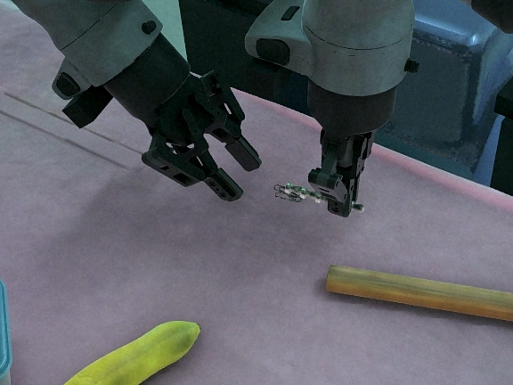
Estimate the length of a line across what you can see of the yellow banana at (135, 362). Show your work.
Physical size: about 3.4 cm
Edges: (126, 345), (145, 379)
Apparent size = sqrt((145 - 126)^2 + (379 - 345)^2) = 39 px
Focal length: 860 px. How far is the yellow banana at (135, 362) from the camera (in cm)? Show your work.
Depth = focal length * physical size / apparent size = 860 * 3.4 / 39 = 75.0 cm
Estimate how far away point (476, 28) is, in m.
1.070
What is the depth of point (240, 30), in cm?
116.9
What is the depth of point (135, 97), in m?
0.798
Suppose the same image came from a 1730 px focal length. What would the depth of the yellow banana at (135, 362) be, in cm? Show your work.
Depth = focal length * physical size / apparent size = 1730 * 3.4 / 39 = 150.8 cm
